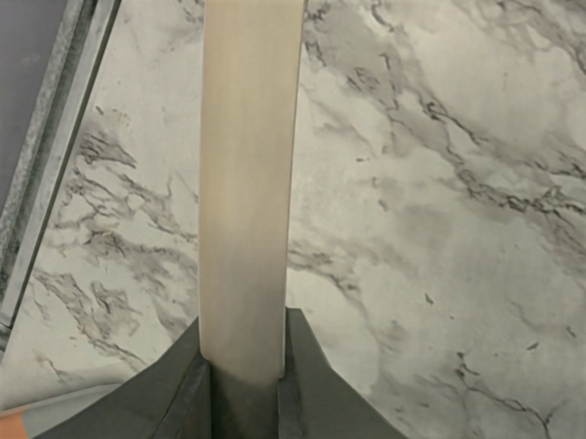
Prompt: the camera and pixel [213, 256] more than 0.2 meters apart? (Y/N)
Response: N.

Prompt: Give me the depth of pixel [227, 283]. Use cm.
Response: 10.2 centimeters.

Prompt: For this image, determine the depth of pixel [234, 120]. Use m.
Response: 0.095 meters.

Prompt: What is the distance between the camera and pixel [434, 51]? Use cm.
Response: 33.4 centimeters.

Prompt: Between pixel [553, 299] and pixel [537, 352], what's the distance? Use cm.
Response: 2.9 centimeters.

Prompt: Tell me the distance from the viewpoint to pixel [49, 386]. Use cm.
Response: 44.4 centimeters.

